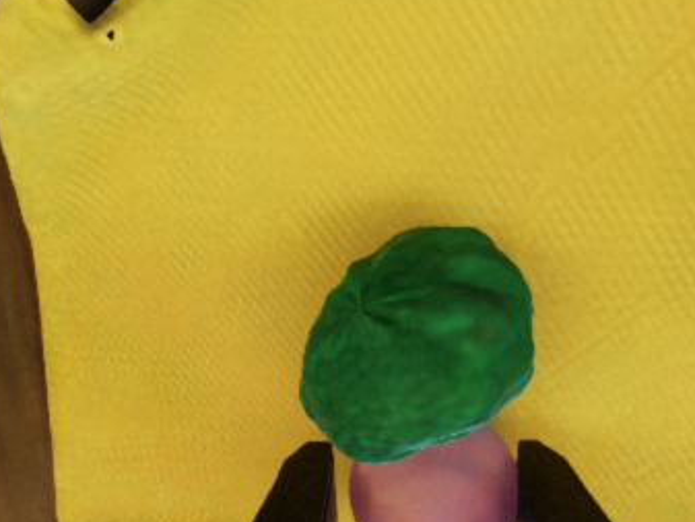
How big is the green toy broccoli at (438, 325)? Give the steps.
True size ≈ 5.0 cm
Opposite edges: (321, 429), (512, 262)
Size in the image = sqrt((512 - 321)^2 + (429 - 262)^2) = 254 px
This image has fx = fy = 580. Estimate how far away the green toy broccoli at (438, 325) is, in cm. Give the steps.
Depth = focal length * true size / size in the image = 580 * 5.0 / 254 = 11.4 cm
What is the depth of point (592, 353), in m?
0.15
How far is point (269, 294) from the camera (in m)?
0.15
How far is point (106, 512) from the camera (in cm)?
16.7
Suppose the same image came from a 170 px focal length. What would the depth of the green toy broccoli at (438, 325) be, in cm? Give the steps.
Depth = focal length * true size / size in the image = 170 * 5.0 / 254 = 3.3 cm
